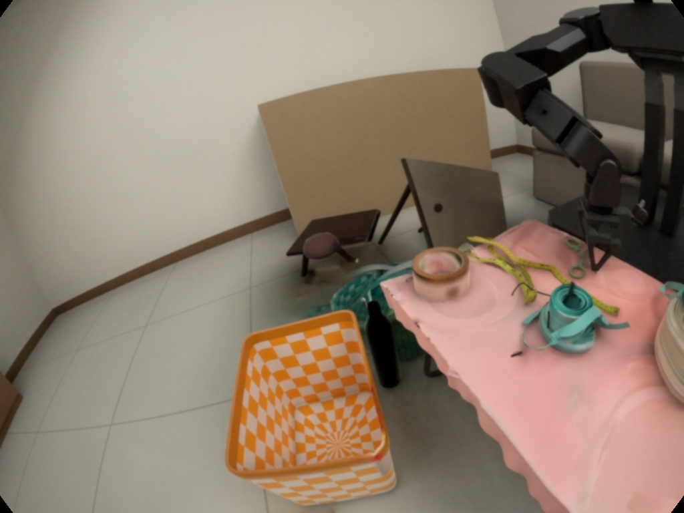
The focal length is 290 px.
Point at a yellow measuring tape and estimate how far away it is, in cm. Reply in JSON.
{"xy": [518, 276], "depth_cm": 44.4}
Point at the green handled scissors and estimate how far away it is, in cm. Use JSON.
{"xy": [583, 260], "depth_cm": 41.9}
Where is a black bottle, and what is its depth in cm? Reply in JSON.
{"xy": [386, 357], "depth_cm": 59.9}
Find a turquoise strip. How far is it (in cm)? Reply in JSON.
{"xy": [592, 310], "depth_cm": 25.5}
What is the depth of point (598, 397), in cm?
21.9
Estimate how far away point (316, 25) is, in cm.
140.8
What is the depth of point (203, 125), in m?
1.505
